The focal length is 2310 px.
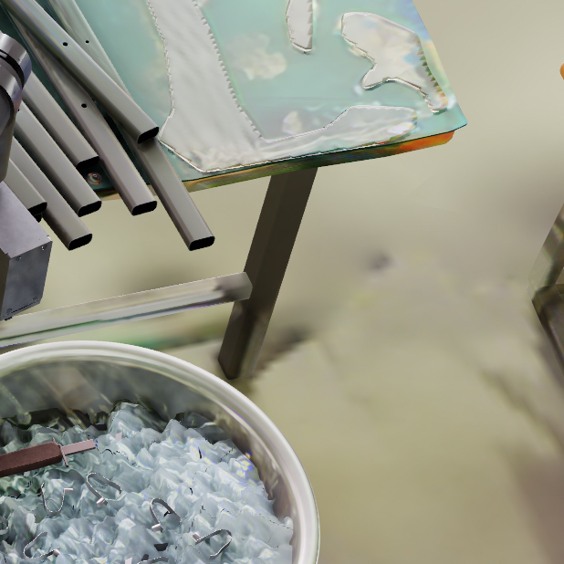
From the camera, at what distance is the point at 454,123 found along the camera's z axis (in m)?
2.451

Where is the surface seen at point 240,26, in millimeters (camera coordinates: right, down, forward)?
(-44, -274, 2482)

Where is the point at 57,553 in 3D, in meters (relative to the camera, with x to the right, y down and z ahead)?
(-0.202, 0.244, 2.074)

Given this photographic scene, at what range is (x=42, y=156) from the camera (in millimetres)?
2276

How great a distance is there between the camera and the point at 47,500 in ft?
6.944

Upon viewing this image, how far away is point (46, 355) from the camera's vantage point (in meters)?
2.163

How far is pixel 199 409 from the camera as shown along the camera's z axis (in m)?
2.193

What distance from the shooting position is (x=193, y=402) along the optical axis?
2.192m

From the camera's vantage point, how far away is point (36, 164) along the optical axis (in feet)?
7.513

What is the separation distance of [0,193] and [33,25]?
465mm

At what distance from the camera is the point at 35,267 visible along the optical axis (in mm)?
1938

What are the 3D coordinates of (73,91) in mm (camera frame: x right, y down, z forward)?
(-211, -192, 2343)

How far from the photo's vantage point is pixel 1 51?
1.818m
